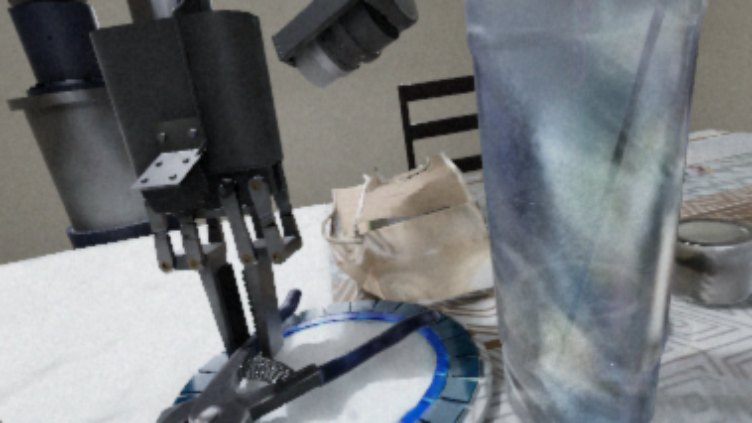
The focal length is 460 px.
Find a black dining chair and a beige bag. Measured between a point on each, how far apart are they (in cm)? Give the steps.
Black dining chair: pixel (435, 90), depth ≈ 128.5 cm
Beige bag: pixel (439, 257), depth ≈ 38.9 cm
Offset in the image plane ≈ 45.7 cm
Depth offset = 128.5 - 38.9 = 89.6 cm
Distance = √(offset in the image plane² + depth offset²) = √(45.7² + 89.6²) = 100.6 cm
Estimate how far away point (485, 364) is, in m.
0.29
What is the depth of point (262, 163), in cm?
26.4
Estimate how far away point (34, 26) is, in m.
0.63
